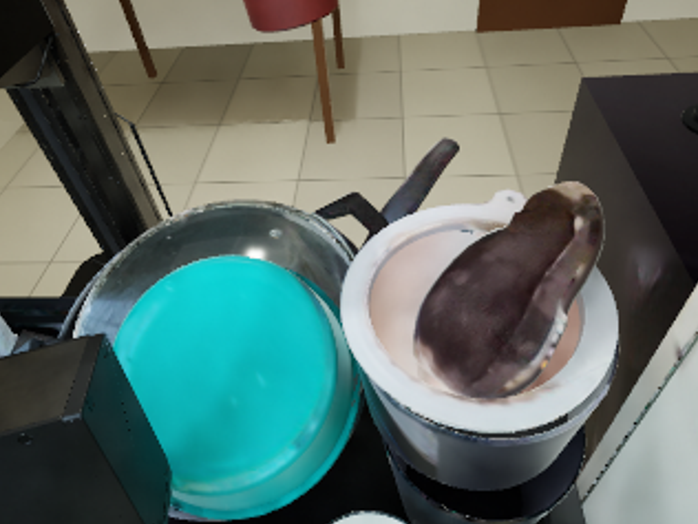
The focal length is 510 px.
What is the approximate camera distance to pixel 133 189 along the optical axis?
1.098 metres

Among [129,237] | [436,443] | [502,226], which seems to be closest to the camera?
[436,443]

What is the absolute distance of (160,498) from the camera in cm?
22.8

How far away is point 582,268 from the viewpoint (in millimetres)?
264

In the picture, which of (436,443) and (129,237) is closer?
(436,443)

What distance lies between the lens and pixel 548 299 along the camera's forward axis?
0.863 feet

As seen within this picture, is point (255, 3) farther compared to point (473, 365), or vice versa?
point (255, 3)

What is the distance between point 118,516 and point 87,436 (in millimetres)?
43

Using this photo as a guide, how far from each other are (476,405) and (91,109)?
941 millimetres

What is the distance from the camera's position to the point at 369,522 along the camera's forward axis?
0.339 meters

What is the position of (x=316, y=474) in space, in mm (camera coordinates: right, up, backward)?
(-21, -137, -350)

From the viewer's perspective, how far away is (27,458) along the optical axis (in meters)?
0.175

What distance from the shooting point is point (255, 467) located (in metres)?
0.291

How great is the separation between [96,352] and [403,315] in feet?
0.619

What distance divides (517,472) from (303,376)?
0.126m

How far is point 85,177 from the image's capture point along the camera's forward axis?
3.606ft

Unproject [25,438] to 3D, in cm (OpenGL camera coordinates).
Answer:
(-10.5, -5.7, -17.1)
